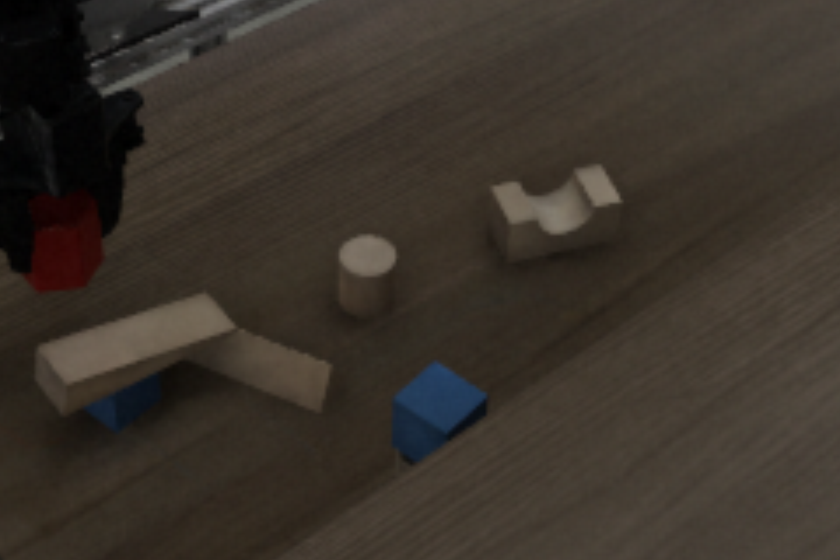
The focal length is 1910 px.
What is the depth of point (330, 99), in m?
1.080
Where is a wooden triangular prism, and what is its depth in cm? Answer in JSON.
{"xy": [250, 365], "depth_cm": 92.2}
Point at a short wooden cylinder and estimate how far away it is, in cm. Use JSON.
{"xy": [355, 257], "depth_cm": 94.6}
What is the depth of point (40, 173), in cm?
82.5
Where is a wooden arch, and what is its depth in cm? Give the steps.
Pixel: (519, 218)
Edge pixels: (486, 227), (622, 199)
Span in pixels = √((622 − 486)² + (227 − 199)²) = 139 px
Real span ≈ 7.2 cm
Depth = focal length × real span ÷ span in pixels = 1910 × 7.2 ÷ 139 = 98.9 cm
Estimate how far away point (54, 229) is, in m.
0.861
